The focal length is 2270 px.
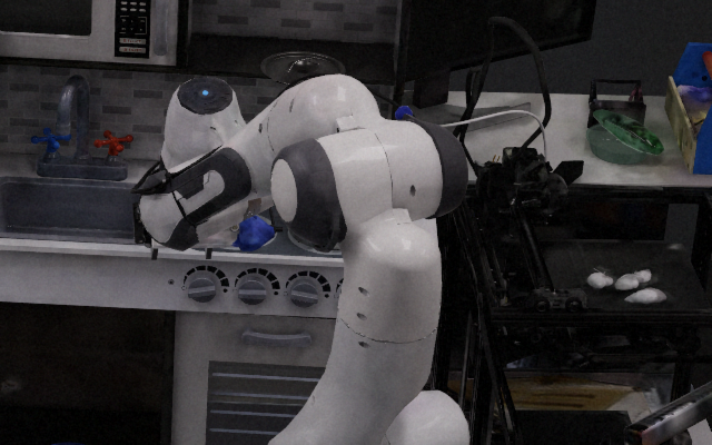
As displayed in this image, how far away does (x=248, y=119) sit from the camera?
335.3 centimetres

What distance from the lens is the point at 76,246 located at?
10.271ft

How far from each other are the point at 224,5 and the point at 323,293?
445mm

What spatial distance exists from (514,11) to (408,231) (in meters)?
1.36

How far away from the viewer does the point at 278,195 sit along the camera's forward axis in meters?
2.40

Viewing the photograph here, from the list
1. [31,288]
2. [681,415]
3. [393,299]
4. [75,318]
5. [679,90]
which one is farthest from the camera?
[679,90]

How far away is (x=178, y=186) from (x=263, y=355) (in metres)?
0.60

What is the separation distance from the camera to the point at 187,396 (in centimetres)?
326.4

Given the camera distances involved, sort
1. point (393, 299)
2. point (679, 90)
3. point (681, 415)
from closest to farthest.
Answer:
point (393, 299) < point (681, 415) < point (679, 90)

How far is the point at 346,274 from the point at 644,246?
1.11 meters

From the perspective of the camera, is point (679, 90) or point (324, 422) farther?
point (679, 90)

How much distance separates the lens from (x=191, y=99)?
109.22 inches

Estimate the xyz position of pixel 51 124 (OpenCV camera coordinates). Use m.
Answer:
(-0.449, -0.145, 3.352)

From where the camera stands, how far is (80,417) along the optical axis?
3560 millimetres

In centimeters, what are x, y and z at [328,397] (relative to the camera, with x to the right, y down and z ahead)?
(-3.0, 19.1, 247.4)

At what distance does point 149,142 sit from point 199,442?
450 mm

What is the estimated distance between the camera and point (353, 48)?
3.28 metres

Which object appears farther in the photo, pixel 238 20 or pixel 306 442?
pixel 238 20

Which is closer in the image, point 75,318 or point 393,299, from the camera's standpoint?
point 393,299

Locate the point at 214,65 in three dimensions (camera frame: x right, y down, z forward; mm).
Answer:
(-200, -221, 3193)

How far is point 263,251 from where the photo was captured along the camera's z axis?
3.15 meters

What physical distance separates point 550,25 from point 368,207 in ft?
4.70

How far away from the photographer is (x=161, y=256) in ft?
10.28
